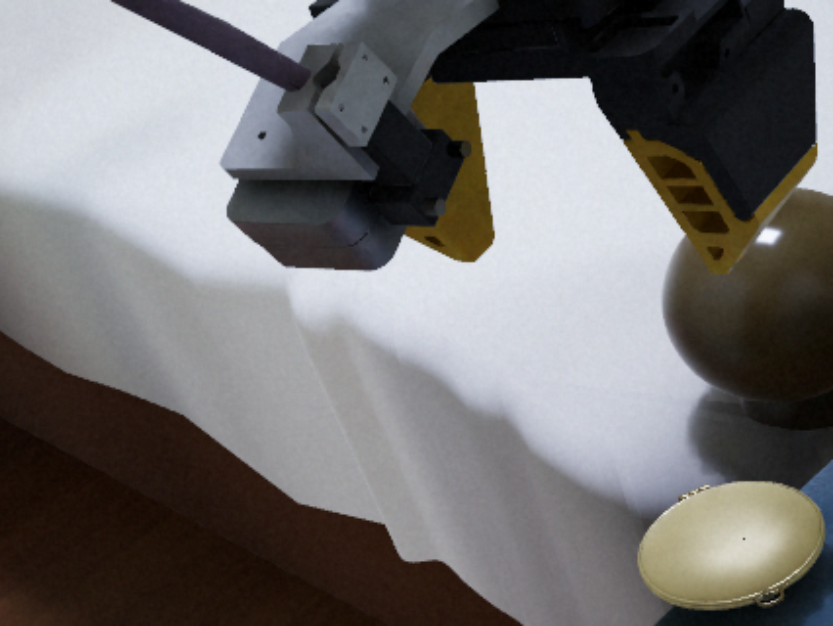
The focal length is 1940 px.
From this photo, how wide is the gold round compact mirror, in cm? No need to be exact. Tell me briefly.
That'd be about 6 centimetres.
Can you tell how far the gold round compact mirror is from the camera, in cm? No need to be exact. Tell me briefly.
Close to 57 centimetres.
